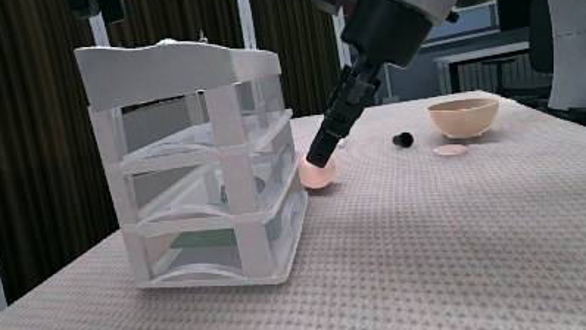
viewer distance to the beige bowl at (454, 120): 62.8 cm
the white organizer at (195, 218) depth value: 30.9 cm
sensor-to-pixel (415, 229) distance: 37.8 cm
camera proximity pixel (312, 111) vs pixel (65, 290): pixel (65, 290)
pixel (541, 318) distance from viewpoint: 24.9 cm
camera range to pixel (292, 99): 141.8 cm
